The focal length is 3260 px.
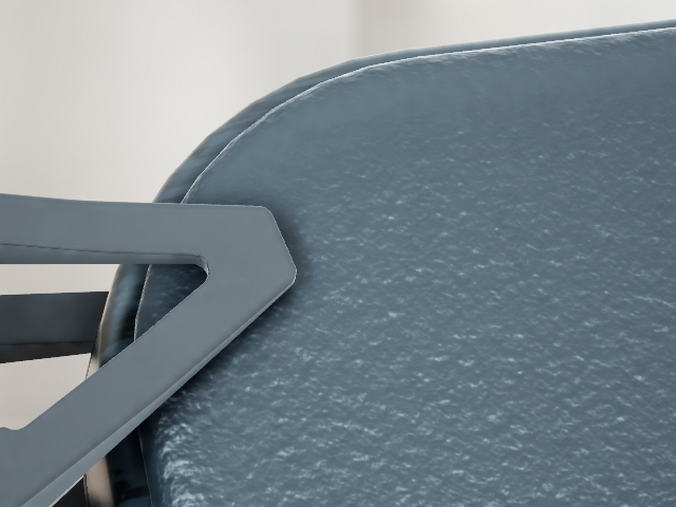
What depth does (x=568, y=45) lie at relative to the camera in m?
0.61

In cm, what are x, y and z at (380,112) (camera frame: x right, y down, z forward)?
(0.8, -2.6, 59.8)

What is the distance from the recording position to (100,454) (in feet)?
1.84

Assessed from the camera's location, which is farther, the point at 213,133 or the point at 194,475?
the point at 213,133

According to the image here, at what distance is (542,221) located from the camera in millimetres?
593

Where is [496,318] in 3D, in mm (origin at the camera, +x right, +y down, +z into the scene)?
(28, 12, 583)

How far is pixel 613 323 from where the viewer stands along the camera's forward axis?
0.59m

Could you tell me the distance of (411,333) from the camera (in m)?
0.58

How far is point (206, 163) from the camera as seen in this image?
1.967 ft

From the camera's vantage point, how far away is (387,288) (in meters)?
0.58

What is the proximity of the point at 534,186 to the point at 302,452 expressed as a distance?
2.72 inches

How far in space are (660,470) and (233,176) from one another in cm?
9.3

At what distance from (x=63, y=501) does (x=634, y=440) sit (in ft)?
0.37

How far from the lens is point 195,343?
1.858 feet

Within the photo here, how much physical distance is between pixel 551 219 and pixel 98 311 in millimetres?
93

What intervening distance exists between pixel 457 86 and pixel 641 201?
0.132ft

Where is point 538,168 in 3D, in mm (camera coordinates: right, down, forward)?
(37, -16, 597)

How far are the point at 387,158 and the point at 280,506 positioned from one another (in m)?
0.07

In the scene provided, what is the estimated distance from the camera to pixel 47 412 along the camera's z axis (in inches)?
21.75
